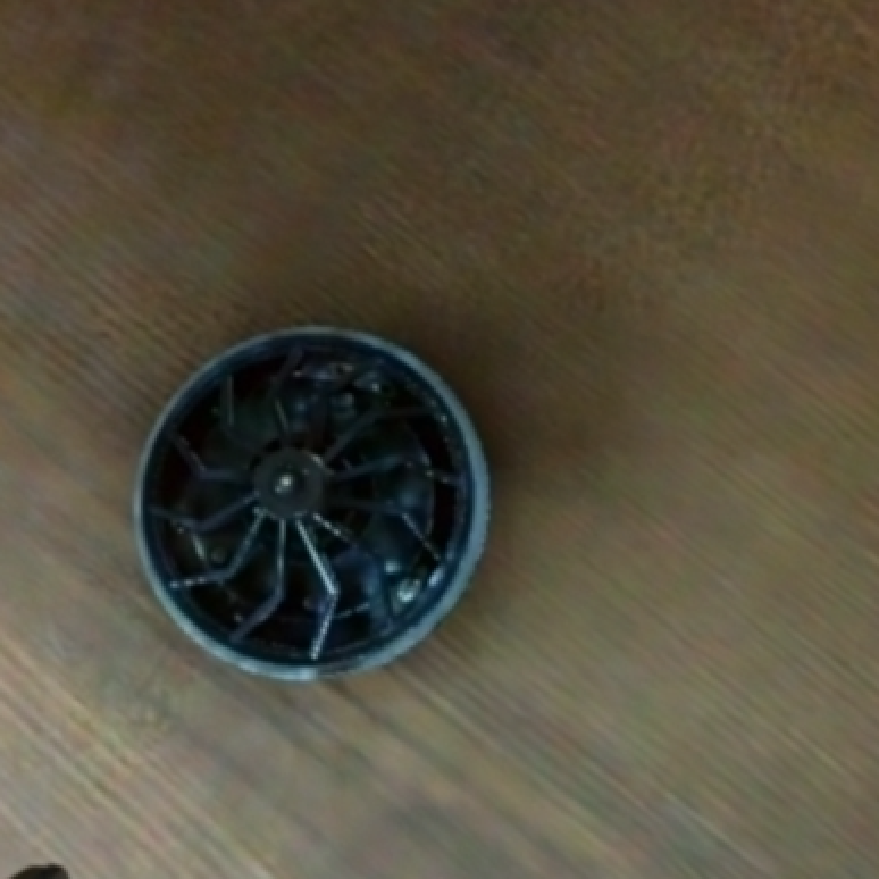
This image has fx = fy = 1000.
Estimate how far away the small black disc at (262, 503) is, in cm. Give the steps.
Real span ≈ 5.1 cm
Endpoints: (134, 503), (488, 503)
Span in the image = 488 - 134 = 354 px
Distance from the camera = focal length · real span / span in the image = 1000 · 5.1 / 354 = 14.4 cm
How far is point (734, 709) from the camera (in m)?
0.161
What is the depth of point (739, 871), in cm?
15.7
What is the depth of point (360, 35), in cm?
18.1
